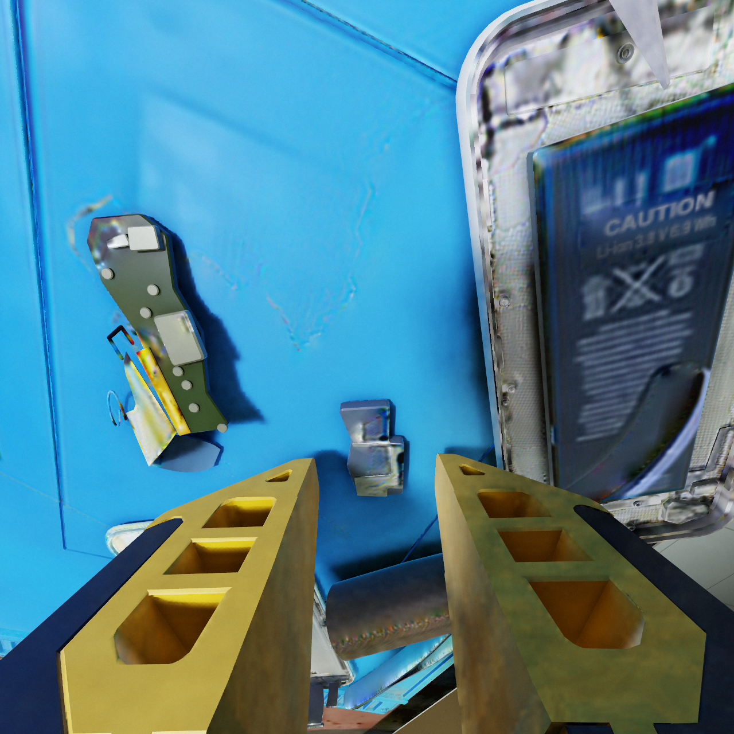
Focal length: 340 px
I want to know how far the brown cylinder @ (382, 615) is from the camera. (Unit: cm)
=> 11.2cm from the camera.
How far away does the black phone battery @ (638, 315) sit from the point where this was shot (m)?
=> About 0.071m from the camera.
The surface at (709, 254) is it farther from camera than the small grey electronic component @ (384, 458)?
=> No.
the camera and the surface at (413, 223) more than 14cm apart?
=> No.
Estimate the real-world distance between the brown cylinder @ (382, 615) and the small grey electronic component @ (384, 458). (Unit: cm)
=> About 5.8cm, straight-line.
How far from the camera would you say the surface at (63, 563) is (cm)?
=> 13.1cm.
